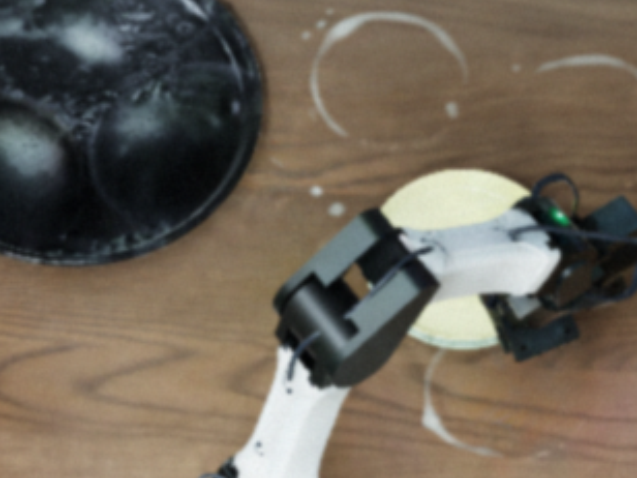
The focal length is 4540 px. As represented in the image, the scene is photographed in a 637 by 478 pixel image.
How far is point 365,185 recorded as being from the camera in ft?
14.31

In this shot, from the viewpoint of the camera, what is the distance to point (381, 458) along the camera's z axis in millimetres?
4217

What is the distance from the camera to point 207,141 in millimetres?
4382

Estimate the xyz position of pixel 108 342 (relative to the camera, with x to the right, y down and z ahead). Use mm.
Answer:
(-198, 97, 4274)

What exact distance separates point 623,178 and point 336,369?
65.6cm

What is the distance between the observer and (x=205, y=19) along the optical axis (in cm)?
444.6

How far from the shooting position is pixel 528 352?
13.540 ft

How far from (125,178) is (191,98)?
0.11 meters

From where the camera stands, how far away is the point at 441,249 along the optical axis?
3842 millimetres

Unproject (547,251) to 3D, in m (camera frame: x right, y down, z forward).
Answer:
(0.198, 0.011, 3.928)

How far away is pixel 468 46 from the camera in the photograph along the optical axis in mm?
4443

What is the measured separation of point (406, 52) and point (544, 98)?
0.14 meters

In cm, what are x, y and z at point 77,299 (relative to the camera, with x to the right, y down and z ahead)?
(-22.8, 5.7, 429.6)

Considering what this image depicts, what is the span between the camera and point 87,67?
14.507 ft

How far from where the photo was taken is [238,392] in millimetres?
4250
